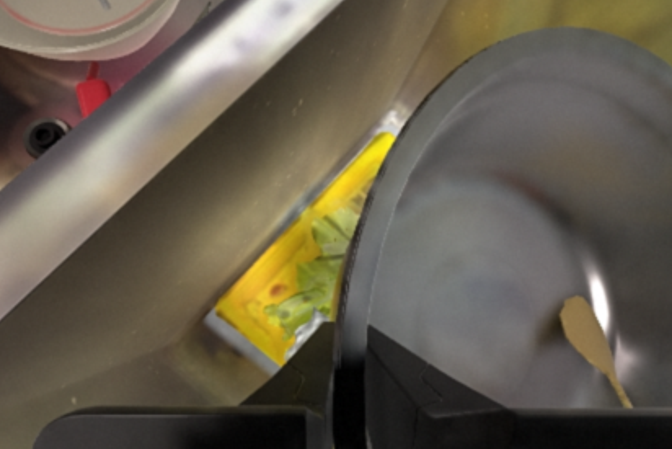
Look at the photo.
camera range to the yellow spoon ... 0.192 meters
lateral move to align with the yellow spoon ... right by 0.148 meters
